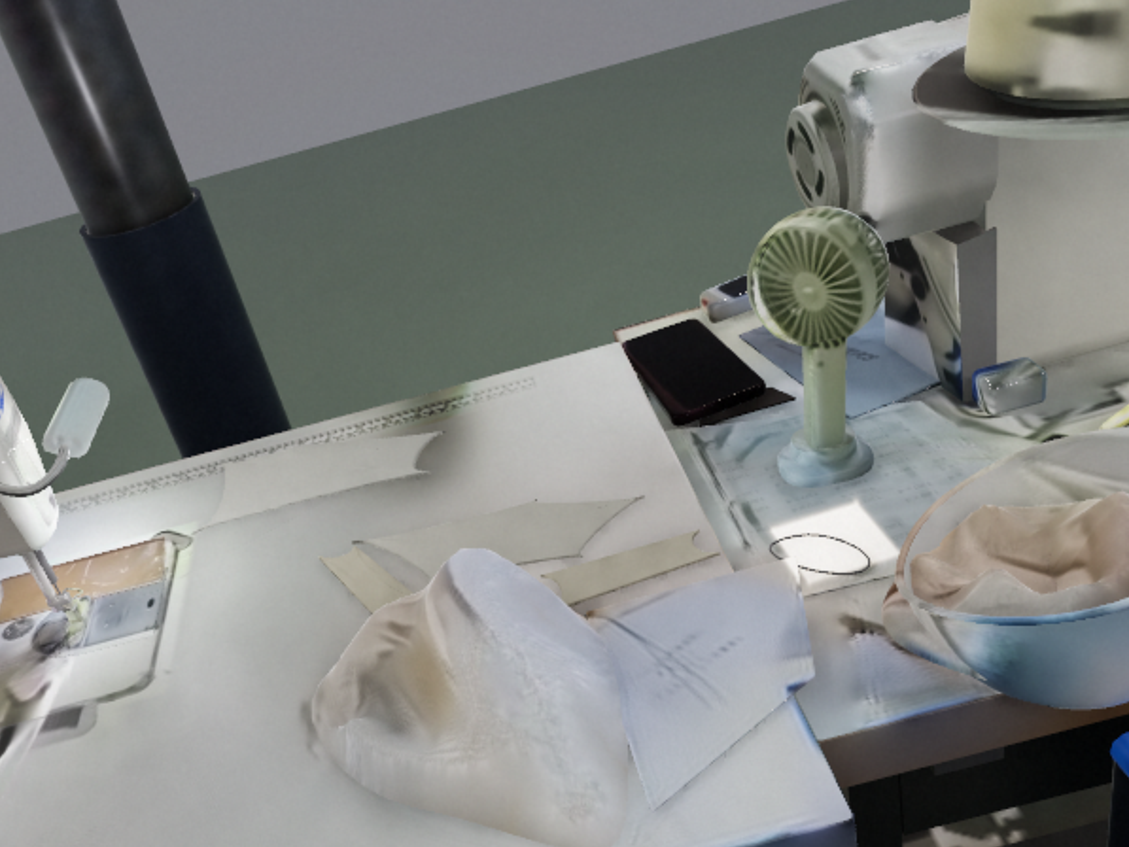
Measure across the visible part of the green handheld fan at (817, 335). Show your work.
Real span ≈ 18.9 cm
Opposite edges: (817, 206), (817, 487)
Span in the image = 487 - 206 = 281 px
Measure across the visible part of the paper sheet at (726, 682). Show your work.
Real span ≈ 10.7 cm
Opposite edges: (622, 711), (813, 659)
Span in the image = sqrt((813 - 622)^2 + (711 - 659)^2) = 198 px
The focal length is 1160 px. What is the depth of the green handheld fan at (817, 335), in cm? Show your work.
Distance from the camera = focal length * real span / span in the image = 1160 * 18.9 / 281 = 78.0 cm
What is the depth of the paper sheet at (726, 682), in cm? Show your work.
Distance from the camera = focal length * real span / span in the image = 1160 * 10.7 / 198 = 62.7 cm
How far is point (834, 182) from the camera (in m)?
0.748
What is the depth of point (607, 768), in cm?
59.0
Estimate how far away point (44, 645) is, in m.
0.819
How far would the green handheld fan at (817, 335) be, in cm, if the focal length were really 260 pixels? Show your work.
Distance from the camera = focal length * real span / span in the image = 260 * 18.9 / 281 = 17.5 cm
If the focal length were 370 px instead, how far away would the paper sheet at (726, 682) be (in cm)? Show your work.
Distance from the camera = focal length * real span / span in the image = 370 * 10.7 / 198 = 20.0 cm
